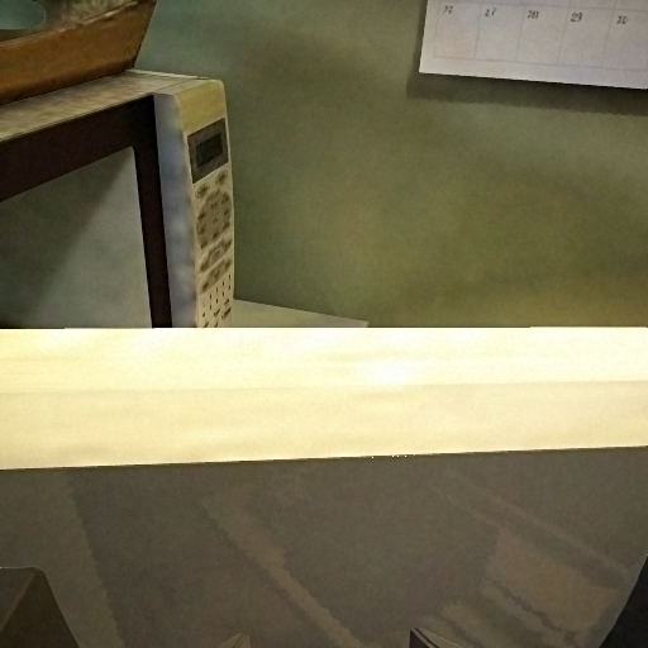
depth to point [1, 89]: 41.8 centimeters
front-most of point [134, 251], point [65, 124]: Point [65, 124]
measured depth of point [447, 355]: 18.5 centimeters
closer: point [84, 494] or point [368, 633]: Point [84, 494]
